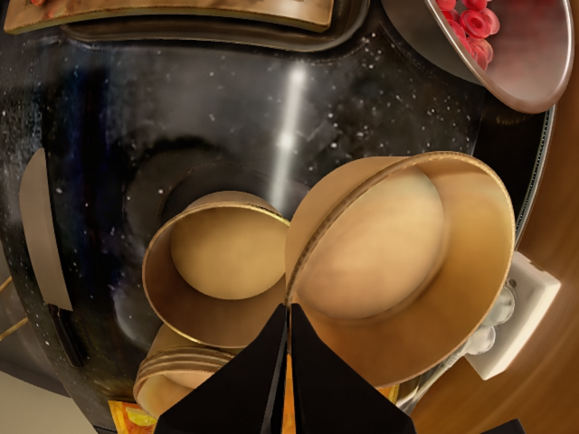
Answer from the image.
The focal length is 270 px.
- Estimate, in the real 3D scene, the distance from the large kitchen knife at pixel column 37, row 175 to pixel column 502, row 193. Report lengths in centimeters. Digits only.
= 36.8
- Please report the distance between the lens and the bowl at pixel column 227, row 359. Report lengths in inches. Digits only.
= 8.8
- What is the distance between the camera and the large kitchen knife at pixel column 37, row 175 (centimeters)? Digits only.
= 18.9
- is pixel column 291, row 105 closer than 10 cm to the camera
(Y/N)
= N
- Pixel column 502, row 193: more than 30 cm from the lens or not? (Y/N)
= N
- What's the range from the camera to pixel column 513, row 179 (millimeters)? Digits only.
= 211
